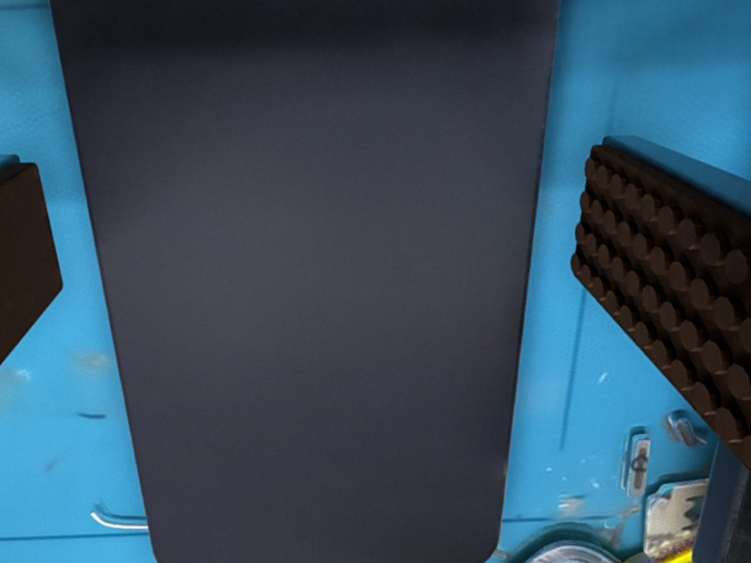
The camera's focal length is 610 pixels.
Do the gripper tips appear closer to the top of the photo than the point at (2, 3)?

No.

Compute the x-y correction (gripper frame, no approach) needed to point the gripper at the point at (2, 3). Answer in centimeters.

The alignment correction needed for the point at (2, 3) in the end effector's frame is 5 cm left and 3 cm up.

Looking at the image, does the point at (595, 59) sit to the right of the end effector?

yes

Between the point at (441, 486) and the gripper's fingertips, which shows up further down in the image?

In the image, the point at (441, 486) appears further down.

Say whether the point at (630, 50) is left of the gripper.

no

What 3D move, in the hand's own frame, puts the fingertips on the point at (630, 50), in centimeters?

Move the gripper 5 cm right, 2 cm up and 1 cm forward.

